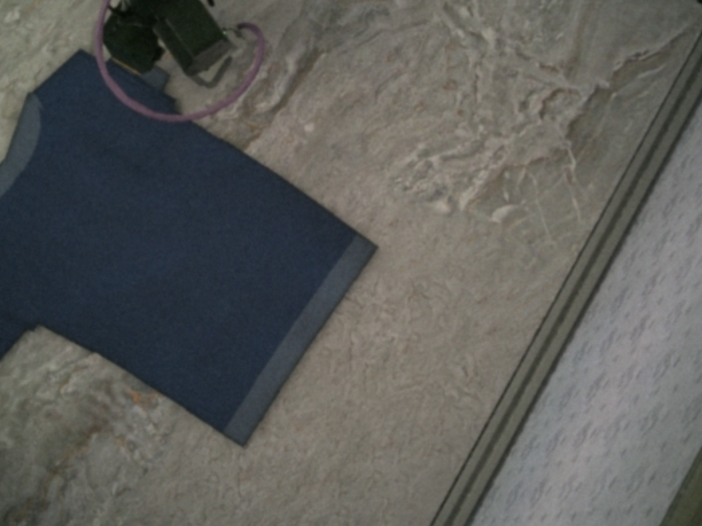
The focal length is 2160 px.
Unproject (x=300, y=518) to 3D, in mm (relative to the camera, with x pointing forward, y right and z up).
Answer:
(2338, -54, -277)

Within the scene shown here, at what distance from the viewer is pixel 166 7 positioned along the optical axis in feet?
6.97

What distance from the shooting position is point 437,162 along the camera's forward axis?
2.41 meters

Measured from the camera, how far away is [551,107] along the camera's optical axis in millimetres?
2431

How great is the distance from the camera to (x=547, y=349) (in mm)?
2405

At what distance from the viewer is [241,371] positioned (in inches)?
92.38

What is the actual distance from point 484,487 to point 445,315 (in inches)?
7.65

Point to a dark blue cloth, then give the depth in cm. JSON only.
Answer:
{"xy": [172, 279], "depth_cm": 235.1}

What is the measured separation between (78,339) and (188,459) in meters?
0.18

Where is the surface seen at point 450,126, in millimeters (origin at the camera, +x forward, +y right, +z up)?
(2415, 111, 153)

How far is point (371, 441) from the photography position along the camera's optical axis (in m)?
2.36

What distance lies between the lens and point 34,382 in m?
2.33

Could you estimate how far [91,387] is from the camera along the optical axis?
2.33m

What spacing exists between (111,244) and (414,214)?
1.101 feet

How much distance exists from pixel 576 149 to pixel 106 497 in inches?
25.58
